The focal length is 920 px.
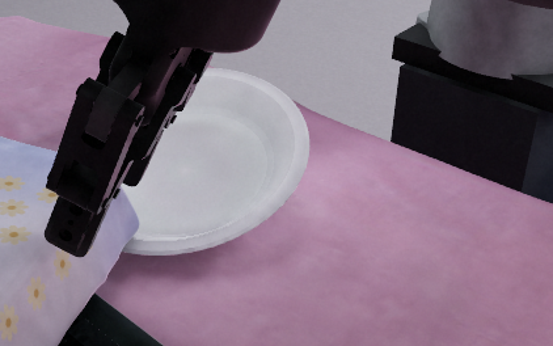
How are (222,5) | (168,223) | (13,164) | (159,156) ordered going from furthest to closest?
(159,156) → (168,223) → (13,164) → (222,5)

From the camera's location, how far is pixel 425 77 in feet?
2.793

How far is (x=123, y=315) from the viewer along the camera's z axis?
20.86 inches

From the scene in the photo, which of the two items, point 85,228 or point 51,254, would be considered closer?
point 85,228

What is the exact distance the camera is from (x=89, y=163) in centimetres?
37.0

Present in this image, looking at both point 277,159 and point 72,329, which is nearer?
point 72,329

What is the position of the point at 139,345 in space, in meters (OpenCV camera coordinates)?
(-0.075, 0.095, 0.505)

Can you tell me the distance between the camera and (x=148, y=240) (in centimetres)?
58.2

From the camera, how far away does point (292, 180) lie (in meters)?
0.603

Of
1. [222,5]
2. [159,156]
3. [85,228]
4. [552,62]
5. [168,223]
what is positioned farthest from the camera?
[552,62]

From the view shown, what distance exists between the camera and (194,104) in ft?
2.263

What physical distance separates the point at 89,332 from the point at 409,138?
467 millimetres

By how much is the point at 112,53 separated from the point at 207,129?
0.921 feet

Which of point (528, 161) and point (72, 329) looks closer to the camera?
point (72, 329)

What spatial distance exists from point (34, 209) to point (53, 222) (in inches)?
3.41

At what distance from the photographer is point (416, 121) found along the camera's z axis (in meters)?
0.877

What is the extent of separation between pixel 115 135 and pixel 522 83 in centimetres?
52.8

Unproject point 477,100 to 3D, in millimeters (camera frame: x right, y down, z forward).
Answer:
(181, -66, 826)

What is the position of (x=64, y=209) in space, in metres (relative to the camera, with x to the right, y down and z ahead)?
(-0.094, 0.016, 0.410)

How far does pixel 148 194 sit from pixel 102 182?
26.3 cm

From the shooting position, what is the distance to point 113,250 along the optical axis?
1.804ft

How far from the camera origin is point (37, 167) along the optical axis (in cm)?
54.3

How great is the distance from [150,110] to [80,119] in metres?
0.042
